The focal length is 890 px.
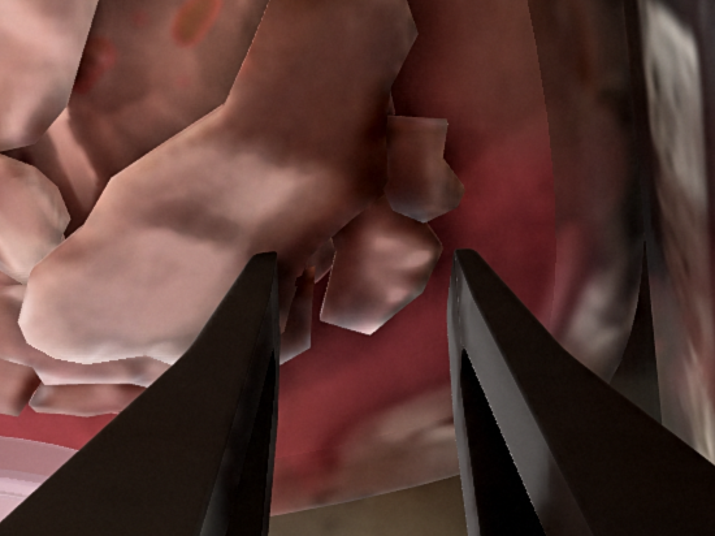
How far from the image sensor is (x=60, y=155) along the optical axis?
0.133 metres

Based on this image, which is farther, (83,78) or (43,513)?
(83,78)

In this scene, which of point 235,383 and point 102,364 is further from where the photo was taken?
point 102,364

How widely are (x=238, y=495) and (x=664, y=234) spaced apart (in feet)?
0.232

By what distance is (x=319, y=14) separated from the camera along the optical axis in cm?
10.9

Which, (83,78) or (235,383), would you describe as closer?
(235,383)

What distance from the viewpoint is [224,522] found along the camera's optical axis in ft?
0.275

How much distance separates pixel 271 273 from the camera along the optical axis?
120 millimetres

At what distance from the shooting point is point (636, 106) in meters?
0.131

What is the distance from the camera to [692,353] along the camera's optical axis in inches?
5.18

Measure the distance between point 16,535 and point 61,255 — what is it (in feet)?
0.170

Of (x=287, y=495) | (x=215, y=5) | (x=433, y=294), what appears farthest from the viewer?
(x=287, y=495)

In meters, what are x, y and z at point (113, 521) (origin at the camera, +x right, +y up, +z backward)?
(-0.019, -0.020, -0.072)

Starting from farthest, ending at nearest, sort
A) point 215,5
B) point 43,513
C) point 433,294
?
1. point 433,294
2. point 215,5
3. point 43,513

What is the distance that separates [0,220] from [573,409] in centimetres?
7.9

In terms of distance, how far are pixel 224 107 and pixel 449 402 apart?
77 millimetres

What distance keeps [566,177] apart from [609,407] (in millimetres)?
60

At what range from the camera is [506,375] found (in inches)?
3.88

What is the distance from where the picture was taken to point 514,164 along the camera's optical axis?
14.0cm

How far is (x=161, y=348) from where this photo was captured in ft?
0.429

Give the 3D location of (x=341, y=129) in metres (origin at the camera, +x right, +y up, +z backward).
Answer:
(-0.002, 0.019, -0.120)

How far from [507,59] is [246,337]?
0.196 feet

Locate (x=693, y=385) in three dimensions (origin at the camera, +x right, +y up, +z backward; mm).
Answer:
(50, -17, -135)
